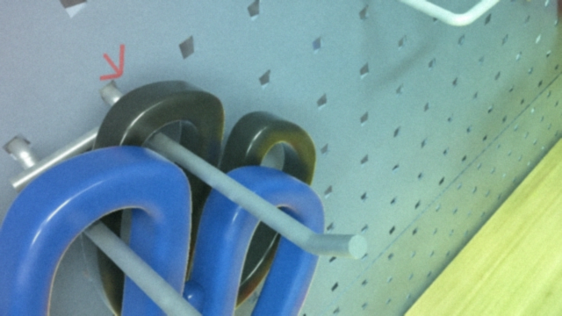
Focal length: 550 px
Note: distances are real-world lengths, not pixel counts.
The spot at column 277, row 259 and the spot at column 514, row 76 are 23.5 cm apart.
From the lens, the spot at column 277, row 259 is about 16.7 cm away.
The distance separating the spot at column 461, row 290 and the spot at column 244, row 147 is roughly 29.4 cm.
